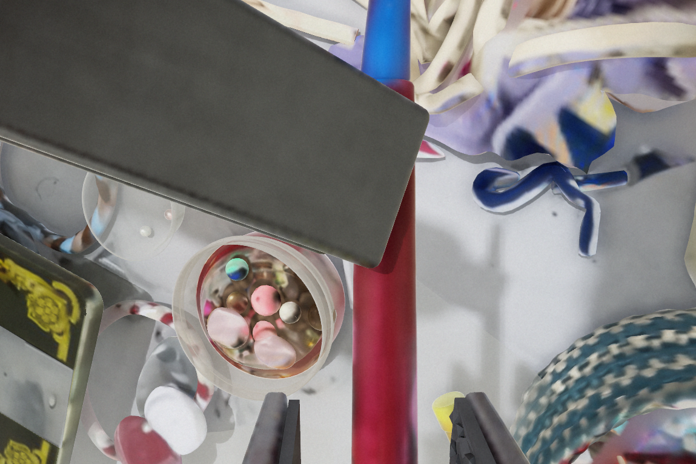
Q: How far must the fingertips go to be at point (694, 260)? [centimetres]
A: About 25.2 centimetres straight-line.
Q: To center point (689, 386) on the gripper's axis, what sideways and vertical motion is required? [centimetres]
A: To center point (689, 386) on the tool axis, the gripper moves 14.4 centimetres to the right and 5.0 centimetres down.
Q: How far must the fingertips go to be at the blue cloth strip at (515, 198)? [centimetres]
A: About 22.0 centimetres straight-line.
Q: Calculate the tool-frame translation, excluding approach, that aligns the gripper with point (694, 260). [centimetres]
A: It's 18.1 centimetres to the right and 1.3 centimetres down.
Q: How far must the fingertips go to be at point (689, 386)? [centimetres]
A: About 18.9 centimetres straight-line.
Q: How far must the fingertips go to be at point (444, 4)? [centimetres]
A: About 22.9 centimetres straight-line.
